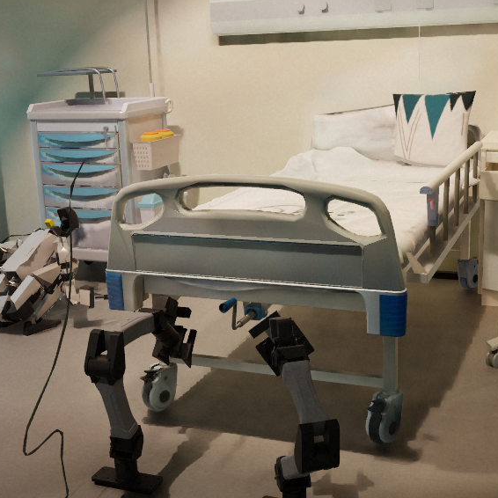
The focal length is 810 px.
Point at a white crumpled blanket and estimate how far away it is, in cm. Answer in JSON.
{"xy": [335, 160], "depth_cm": 365.3}
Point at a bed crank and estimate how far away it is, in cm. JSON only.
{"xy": [249, 316], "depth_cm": 235.6}
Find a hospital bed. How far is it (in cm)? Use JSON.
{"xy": [255, 251], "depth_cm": 229.2}
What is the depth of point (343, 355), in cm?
316.8
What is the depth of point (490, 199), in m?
3.33
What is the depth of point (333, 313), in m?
3.66
